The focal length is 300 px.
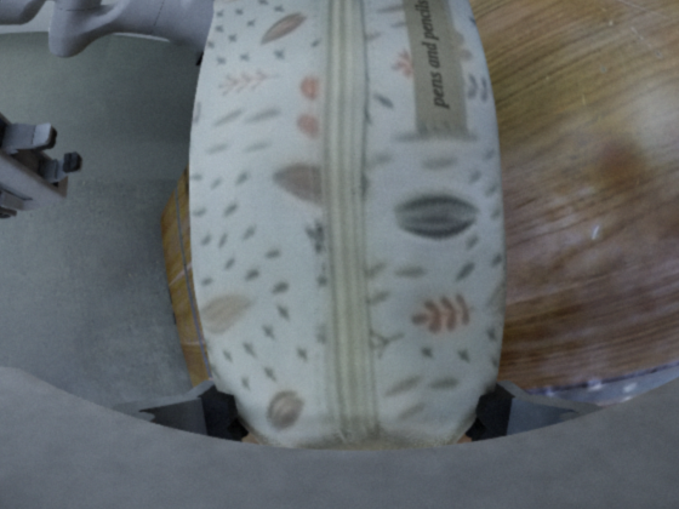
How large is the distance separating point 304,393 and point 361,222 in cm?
4.4

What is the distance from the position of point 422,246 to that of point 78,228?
3.184ft

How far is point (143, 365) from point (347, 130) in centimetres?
90.4

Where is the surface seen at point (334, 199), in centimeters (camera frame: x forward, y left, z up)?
(7.2, 0.1, 1.3)

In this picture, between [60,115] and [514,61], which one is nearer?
[514,61]

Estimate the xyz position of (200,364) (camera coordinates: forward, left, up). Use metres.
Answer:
(0.659, 0.344, -0.267)

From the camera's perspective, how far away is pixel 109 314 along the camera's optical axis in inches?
26.26

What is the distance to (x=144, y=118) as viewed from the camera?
85.2cm

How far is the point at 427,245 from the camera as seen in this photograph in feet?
0.245

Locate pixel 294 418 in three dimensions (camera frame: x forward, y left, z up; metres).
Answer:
(0.070, 0.012, -0.042)

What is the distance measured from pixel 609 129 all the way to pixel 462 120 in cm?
14.0

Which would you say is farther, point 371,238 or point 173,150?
point 173,150

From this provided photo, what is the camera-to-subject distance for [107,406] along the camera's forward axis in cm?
58.2

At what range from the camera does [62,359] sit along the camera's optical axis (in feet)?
1.753

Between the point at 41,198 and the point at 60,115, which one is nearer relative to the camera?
the point at 41,198

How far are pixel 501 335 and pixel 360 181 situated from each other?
0.185 ft

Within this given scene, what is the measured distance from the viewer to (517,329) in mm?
172

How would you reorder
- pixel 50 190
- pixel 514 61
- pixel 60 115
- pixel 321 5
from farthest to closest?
pixel 60 115 > pixel 50 190 > pixel 514 61 > pixel 321 5

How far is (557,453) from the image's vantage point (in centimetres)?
2.8

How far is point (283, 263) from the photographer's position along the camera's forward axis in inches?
2.93

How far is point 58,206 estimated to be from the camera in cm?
61.1

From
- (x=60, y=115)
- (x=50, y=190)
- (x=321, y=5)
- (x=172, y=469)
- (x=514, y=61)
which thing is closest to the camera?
(x=172, y=469)

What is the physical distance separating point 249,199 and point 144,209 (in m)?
0.950
